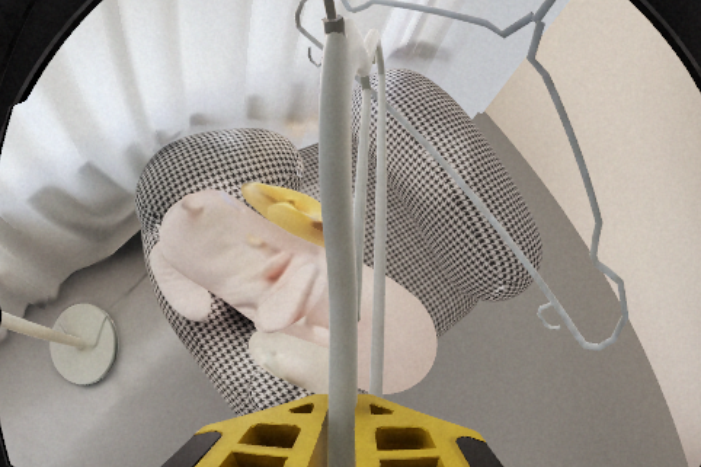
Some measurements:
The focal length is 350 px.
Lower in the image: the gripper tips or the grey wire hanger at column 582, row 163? the gripper tips
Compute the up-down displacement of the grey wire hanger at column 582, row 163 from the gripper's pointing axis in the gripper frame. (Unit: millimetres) up 60
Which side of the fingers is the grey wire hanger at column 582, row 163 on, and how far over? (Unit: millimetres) right 140
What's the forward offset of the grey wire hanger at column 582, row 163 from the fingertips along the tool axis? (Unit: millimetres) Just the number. 124
